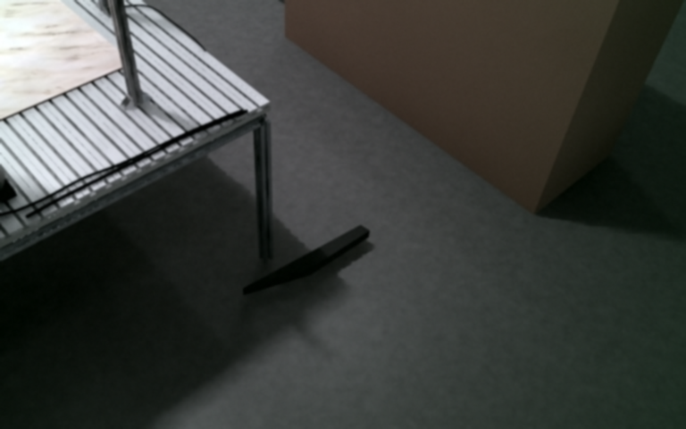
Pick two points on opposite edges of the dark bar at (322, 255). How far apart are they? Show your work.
Actual size: about 46.7 cm
Opposite edges: (260, 290), (369, 231)
Apparent size = sqrt((369 - 260)^2 + (290 - 231)^2) = 124 px
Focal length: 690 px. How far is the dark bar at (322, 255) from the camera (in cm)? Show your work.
Distance = focal length * actual size / apparent size = 690 * 46.7 / 124 = 259.9 cm
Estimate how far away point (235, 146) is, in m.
2.966
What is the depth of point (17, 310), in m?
2.353
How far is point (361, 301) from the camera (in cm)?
246.6
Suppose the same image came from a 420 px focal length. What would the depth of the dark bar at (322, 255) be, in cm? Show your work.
Distance = focal length * actual size / apparent size = 420 * 46.7 / 124 = 158.2 cm
